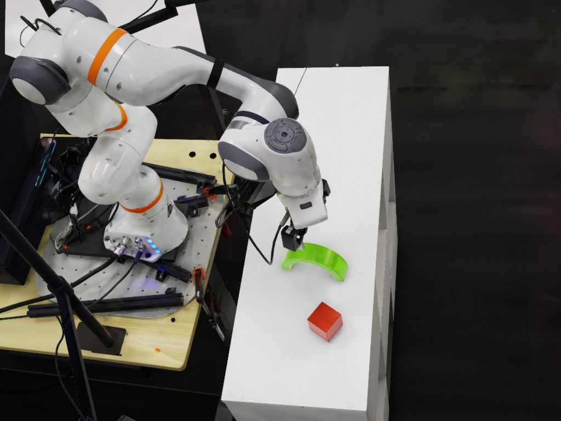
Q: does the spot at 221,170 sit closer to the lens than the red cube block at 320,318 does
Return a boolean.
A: False
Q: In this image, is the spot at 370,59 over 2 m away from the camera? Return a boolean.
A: True
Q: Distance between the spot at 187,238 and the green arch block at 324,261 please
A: 0.50 m
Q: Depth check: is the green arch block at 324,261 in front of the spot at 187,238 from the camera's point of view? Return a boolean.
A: True
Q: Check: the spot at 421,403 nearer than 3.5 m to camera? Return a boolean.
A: True
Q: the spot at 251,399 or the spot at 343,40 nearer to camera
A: The spot at 251,399
